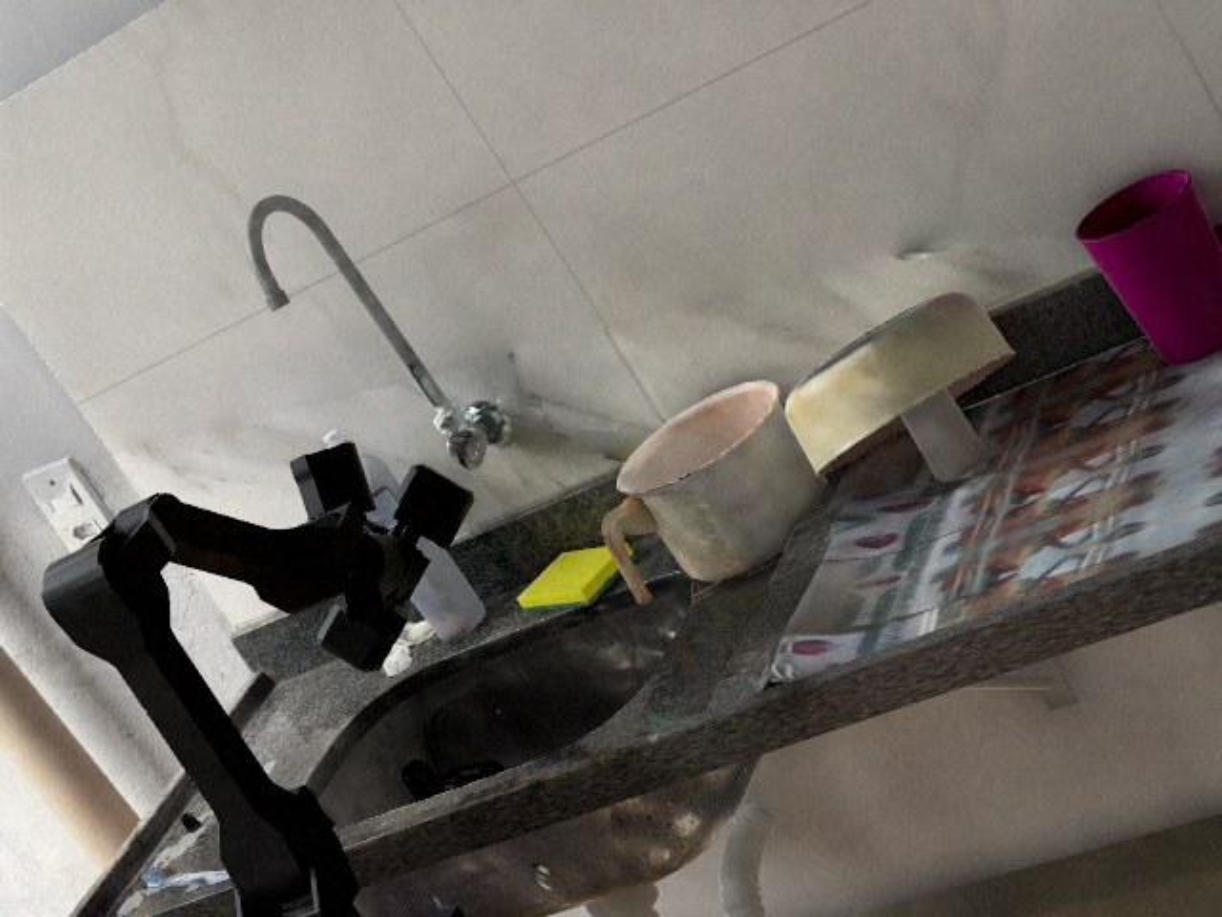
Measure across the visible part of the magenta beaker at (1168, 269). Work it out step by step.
Physical size ≈ 9.0 cm
Edge pixels: (1123, 303), (1215, 236)
Apparent size = √((1215 − 1123)² + (303 − 236)²) = 114 px
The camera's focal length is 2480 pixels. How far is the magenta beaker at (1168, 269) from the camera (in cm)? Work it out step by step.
Distance from the camera = focal length × physical size / apparent size = 2480 × 9.0 / 114 = 195.8 cm
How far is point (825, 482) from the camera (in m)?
2.22
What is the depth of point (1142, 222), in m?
1.96
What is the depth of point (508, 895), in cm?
218.1
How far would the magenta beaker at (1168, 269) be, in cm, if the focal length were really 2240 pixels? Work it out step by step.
Distance from the camera = focal length × physical size / apparent size = 2240 × 9.0 / 114 = 176.8 cm
